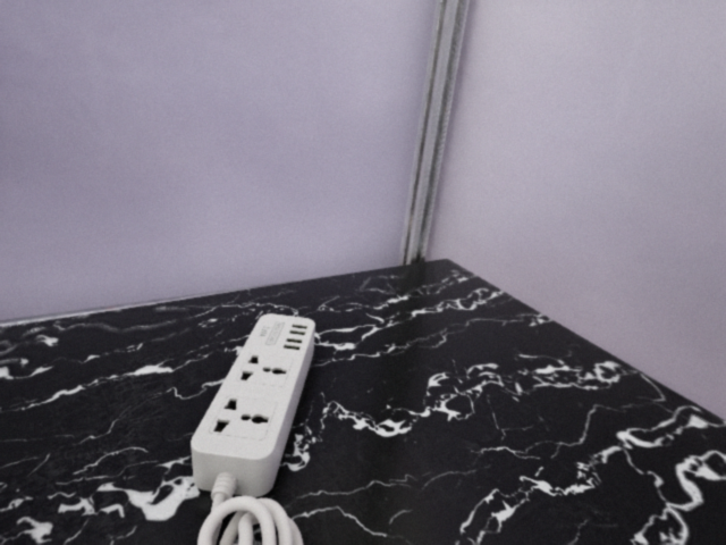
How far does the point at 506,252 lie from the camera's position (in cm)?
56.8

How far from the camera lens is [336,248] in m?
0.64

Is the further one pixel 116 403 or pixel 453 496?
pixel 116 403

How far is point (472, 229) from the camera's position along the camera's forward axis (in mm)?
612

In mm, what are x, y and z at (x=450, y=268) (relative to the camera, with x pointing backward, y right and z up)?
(-615, 119, 5)

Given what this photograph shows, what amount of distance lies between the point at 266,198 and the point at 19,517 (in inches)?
15.30

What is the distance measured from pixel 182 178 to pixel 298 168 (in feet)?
0.45

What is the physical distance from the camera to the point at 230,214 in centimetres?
54.1

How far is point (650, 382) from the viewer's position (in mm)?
418

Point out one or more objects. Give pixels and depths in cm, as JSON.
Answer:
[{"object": "white power strip", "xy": [230, 432], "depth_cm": 27.0}, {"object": "coiled white cable", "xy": [259, 513], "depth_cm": 22.4}]

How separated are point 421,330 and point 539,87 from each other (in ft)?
0.97

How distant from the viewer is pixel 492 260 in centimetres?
58.9

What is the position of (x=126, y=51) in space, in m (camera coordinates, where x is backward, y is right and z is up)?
(-0.424, -0.221, 0.207)

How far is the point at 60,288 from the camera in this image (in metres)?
0.48

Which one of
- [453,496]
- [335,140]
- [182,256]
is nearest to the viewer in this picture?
[453,496]

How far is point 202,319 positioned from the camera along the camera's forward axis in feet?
1.43

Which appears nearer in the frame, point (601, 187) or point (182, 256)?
point (601, 187)

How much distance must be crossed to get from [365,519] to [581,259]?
357 mm
